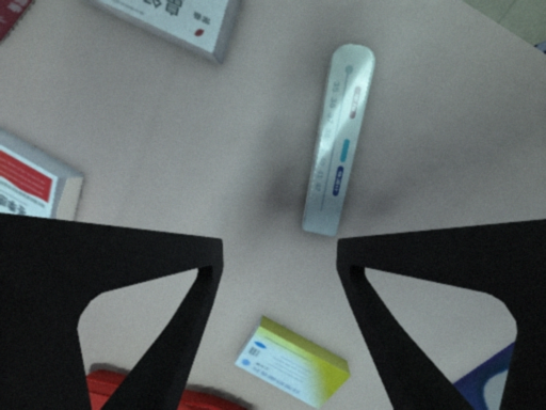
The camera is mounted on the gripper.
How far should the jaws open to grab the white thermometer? approximately 0.030 metres
